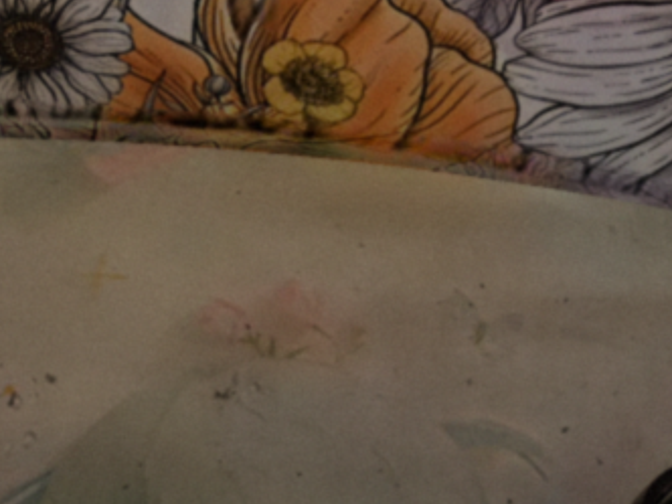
point (x=308, y=409) depth: 12.4 inches.
distance from camera to point (x=35, y=282): 13.5 inches.
point (x=158, y=177) or point (x=108, y=420) farther away: Point (x=158, y=177).
point (x=308, y=409) distance from point (x=620, y=203): 9.9 inches.
distance between point (x=7, y=169) and point (x=35, y=282): 3.7 inches.
point (x=620, y=203) farther than point (x=57, y=258) by: 3.2 inches.
